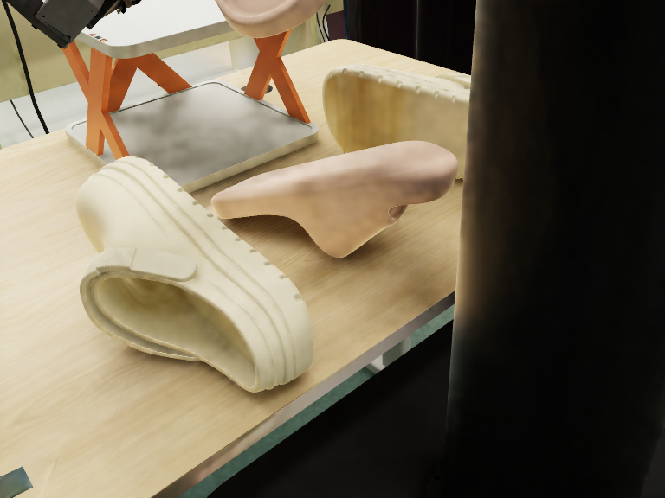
(1) Of the spot at pixel column 351, row 467 and the slipper at column 341, row 186, which has the smaller depth?
Solution: The slipper at column 341, row 186.
(2) Of the spot at pixel column 340, row 116 and the cream clog at column 155, row 242, which has the smaller depth?
Solution: The cream clog at column 155, row 242.
(3) Of the spot at pixel column 398, row 29 and the spot at pixel column 287, row 357, which has the smaller depth?
Solution: The spot at pixel column 287, row 357.
(4) Of the spot at pixel column 109, row 186 and the spot at pixel column 13, row 436, which has the smaller depth?
Solution: The spot at pixel column 13, row 436.
(5) What's the distance from my viewpoint to the spot at pixel column 488, row 314 (cm)?
Solution: 44.5 centimeters.
(6) How much is the distance from the cream clog at column 155, row 242 to the slipper at column 341, row 186 (cm)?
Solution: 15.9 centimeters.
(7) What is the Euclidean distance between the spot at pixel column 351, row 467 and the spot at pixel column 398, row 29 (cm)?
Solution: 199.8 centimeters.
(8) So how far is the spot at pixel column 109, row 186 from the spot at pixel column 488, row 314 (cm)?
Solution: 31.6 centimeters.
